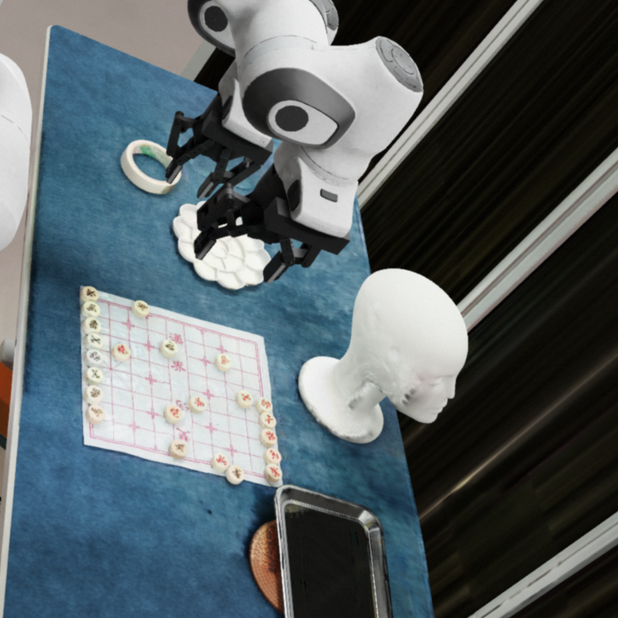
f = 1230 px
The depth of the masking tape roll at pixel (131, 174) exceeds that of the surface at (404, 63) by 0.7 meters.
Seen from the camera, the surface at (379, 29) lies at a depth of 2.4 meters.
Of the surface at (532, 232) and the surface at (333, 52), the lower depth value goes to the surface at (333, 52).
